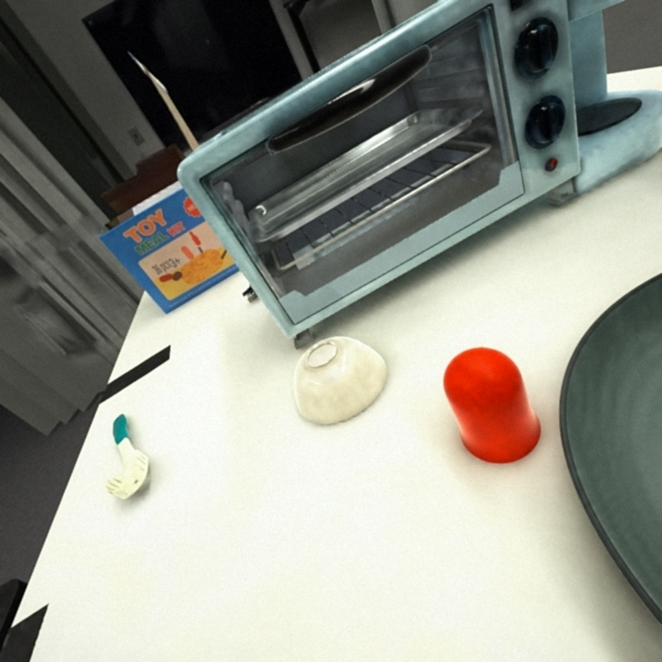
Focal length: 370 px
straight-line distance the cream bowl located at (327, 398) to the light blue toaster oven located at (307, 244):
133 mm.
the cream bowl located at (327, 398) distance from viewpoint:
282 mm.
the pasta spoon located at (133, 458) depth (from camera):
365 mm.
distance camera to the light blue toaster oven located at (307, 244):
321 mm.
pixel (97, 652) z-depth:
234 mm.
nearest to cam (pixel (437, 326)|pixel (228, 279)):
Pixel (437, 326).
